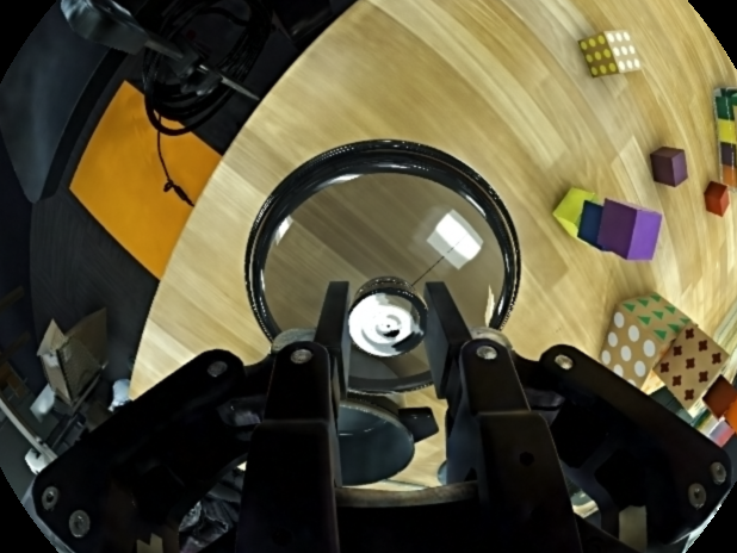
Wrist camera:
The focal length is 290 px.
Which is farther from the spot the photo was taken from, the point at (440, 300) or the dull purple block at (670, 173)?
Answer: the dull purple block at (670, 173)
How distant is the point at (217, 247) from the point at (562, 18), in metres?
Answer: approximately 0.292 m
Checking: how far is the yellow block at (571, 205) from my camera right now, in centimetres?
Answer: approximately 15.2 cm
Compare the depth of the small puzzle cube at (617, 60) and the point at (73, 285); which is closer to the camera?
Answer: the small puzzle cube at (617, 60)
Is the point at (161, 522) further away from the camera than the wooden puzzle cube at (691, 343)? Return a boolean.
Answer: false
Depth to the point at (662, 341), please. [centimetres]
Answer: approximately 13.9 cm
